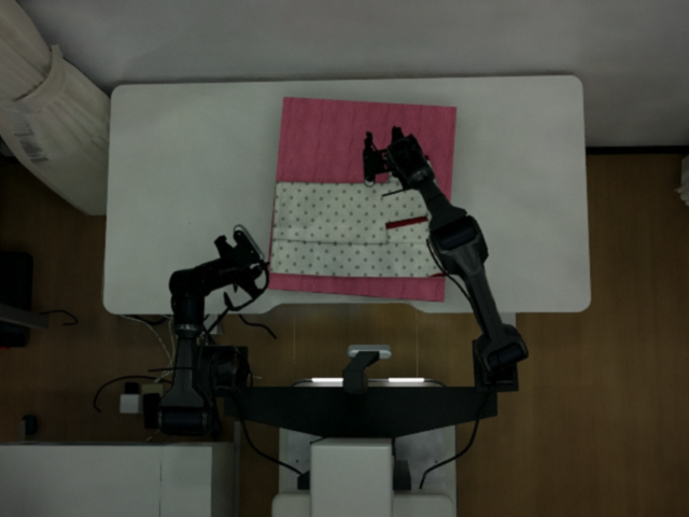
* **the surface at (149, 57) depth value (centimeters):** 241
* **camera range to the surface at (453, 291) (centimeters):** 242
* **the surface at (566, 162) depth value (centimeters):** 245
